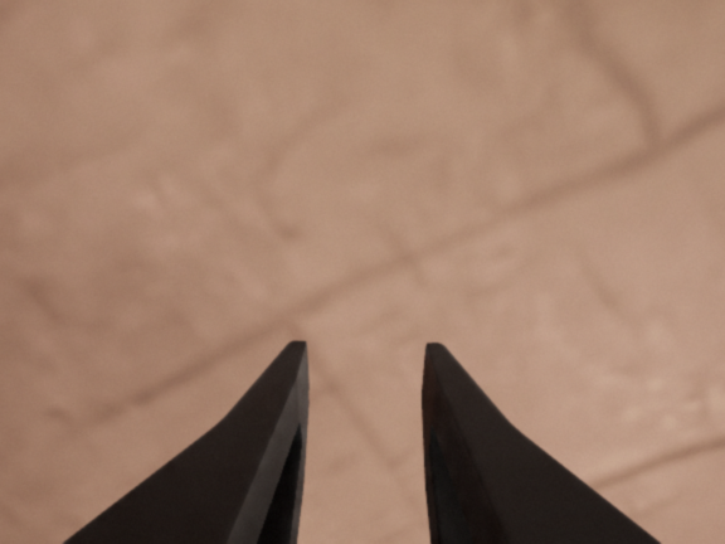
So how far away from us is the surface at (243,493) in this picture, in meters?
0.066 m
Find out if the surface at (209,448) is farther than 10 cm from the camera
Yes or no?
no
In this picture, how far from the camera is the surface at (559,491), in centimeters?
6.7 cm
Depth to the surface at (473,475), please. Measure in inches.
2.8 in
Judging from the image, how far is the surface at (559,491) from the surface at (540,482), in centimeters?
0.2 cm
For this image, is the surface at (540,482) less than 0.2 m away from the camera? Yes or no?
yes
